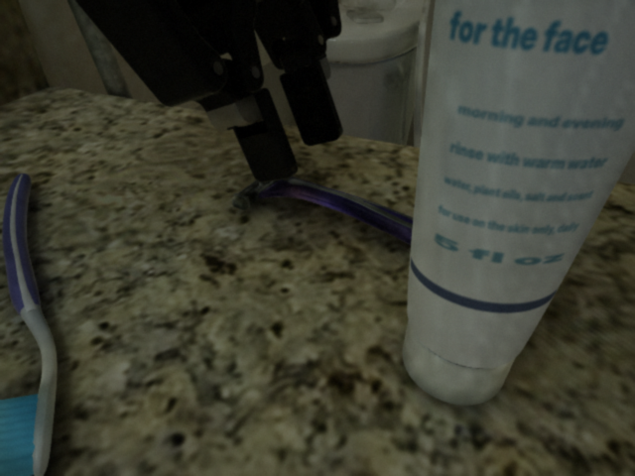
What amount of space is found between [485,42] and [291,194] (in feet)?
0.48

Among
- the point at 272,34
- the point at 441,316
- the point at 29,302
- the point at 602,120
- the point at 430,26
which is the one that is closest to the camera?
the point at 602,120

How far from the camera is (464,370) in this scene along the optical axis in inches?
5.14

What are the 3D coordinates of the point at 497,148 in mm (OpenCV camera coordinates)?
(38, -19, 92)

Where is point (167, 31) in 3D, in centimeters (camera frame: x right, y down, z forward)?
(-4.6, -6.4, 13.5)

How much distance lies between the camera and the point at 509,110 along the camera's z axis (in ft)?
0.29

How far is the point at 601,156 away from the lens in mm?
91

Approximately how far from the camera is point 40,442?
0.12 metres

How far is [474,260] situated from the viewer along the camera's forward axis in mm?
107

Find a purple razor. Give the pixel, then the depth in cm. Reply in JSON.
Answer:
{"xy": [367, 209], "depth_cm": 20.5}

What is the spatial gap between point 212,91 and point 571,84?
110 mm

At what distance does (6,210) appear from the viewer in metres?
0.21

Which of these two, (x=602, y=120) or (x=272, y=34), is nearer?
(x=602, y=120)

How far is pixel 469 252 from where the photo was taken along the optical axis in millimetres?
107

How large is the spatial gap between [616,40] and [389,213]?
12.9 centimetres

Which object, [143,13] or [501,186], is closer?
[501,186]

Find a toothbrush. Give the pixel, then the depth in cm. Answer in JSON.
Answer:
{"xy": [16, 446], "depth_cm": 11.8}

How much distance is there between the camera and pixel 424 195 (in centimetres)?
10.9

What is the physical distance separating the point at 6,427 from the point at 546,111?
0.514 feet
